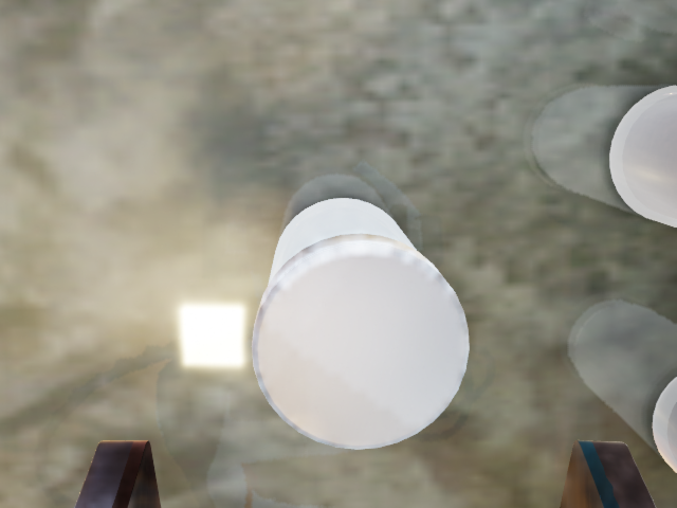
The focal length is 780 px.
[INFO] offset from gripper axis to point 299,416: Left by 1.2cm / down by 1.7cm.
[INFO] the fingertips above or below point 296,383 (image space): Below.
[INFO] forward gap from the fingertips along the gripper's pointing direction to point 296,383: 3.0cm.
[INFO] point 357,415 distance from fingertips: 3.3cm.
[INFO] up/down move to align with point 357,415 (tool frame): Down by 1.7cm.
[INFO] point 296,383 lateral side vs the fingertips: Left.
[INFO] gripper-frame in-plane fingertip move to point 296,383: Left by 1.2cm / down by 1.1cm.
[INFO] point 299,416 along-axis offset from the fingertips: 2.8cm.
